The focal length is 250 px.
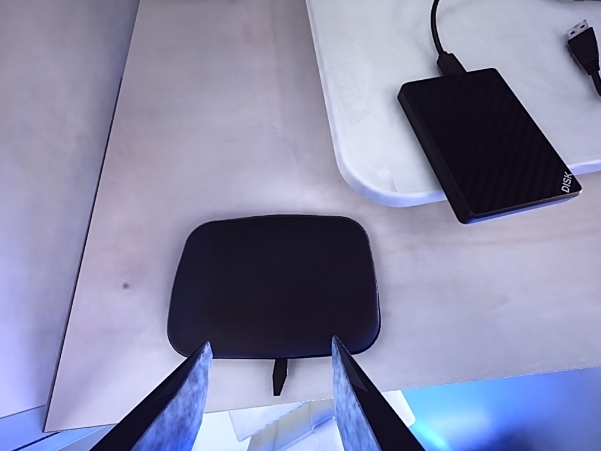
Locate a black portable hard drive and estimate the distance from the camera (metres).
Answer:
(479, 124), 0.176 metres

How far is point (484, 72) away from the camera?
19.6 cm

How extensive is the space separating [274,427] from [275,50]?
573 millimetres

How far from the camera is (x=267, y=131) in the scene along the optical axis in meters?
0.268

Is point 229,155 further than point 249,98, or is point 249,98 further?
point 249,98

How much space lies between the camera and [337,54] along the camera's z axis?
0.224 meters

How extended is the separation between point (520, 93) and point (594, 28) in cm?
12.8

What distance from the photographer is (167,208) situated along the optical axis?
0.752ft

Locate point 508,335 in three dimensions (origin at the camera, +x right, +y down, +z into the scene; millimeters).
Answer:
(164, 88, 189)

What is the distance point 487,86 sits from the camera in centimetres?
19.1

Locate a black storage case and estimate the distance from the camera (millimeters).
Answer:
[314, 271], 172 millimeters

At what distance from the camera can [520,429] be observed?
0.752 m

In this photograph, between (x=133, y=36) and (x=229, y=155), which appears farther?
(x=133, y=36)

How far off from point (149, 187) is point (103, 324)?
4.88 inches

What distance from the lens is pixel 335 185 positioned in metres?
0.242

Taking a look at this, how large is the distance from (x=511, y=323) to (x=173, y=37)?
1.569ft

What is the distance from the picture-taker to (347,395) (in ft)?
0.255

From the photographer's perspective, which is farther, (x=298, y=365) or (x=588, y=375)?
(x=588, y=375)

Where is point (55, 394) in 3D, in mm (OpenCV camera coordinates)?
(-173, 120, 169)
